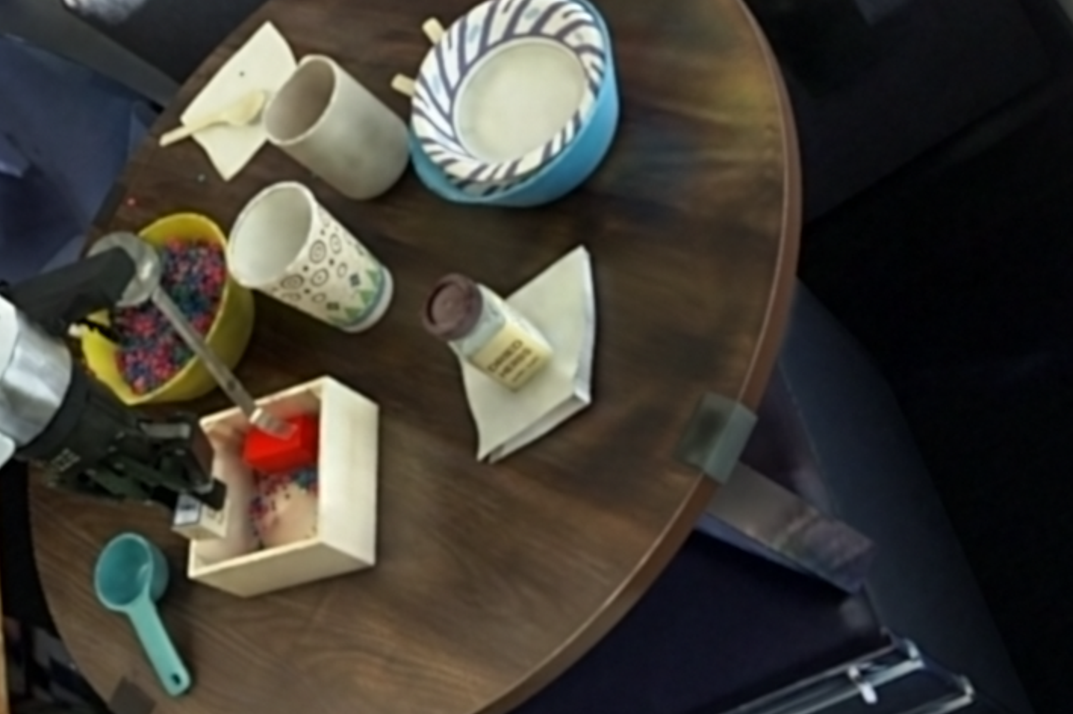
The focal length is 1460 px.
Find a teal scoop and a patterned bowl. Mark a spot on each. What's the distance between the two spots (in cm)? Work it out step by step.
Teal scoop: at (129, 561), depth ≈ 122.5 cm
Patterned bowl: at (550, 52), depth ≈ 109.4 cm
Difference across the image ≈ 52.3 cm
Depth difference = 122.5 − 109.4 = 13.1 cm
Total distance = √(difference across the image² + depth difference²) = √(52.3² + 13.1²) = 53.9 cm
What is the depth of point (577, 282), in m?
1.038
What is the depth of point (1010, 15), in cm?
190.0
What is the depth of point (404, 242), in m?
1.182
